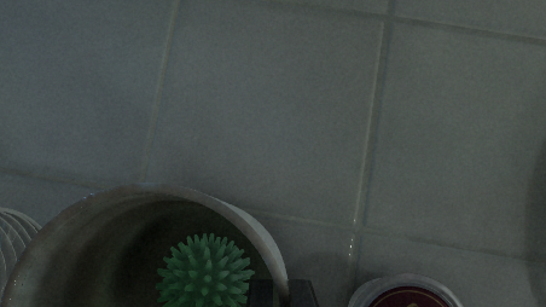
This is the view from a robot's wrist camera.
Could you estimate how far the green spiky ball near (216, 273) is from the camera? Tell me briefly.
7.9 inches.
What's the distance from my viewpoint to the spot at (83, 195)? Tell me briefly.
Depth: 10.0 inches.
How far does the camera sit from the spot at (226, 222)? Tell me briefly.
Roughly 9.1 inches.
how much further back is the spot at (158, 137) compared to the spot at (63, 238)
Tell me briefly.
4.1 inches more distance.
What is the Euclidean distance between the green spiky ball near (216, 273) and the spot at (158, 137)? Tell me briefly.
About 3.4 inches.
